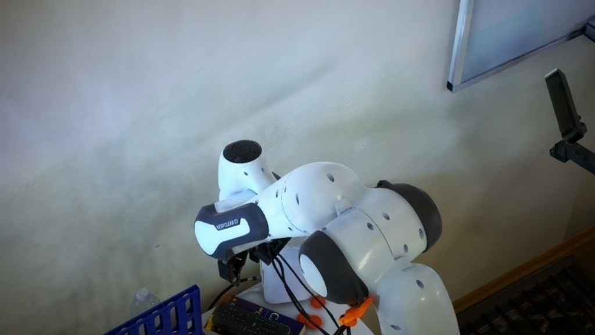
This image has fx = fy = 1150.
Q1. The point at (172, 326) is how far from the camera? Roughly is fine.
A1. Roughly 8 feet.

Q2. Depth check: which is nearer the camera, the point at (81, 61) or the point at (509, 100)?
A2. The point at (81, 61).

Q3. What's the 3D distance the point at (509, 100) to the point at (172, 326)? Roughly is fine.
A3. Roughly 3 feet.

